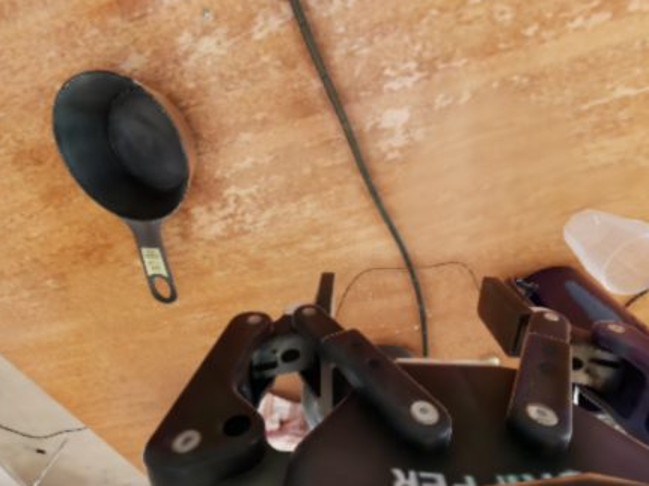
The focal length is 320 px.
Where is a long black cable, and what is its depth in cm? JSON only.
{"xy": [306, 32], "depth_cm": 19.6}
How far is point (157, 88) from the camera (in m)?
0.22
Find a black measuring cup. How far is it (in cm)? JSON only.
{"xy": [116, 136], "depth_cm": 23.6}
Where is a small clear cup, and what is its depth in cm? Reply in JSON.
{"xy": [630, 250], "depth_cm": 25.4}
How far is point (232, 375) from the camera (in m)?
0.09
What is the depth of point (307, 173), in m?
0.25
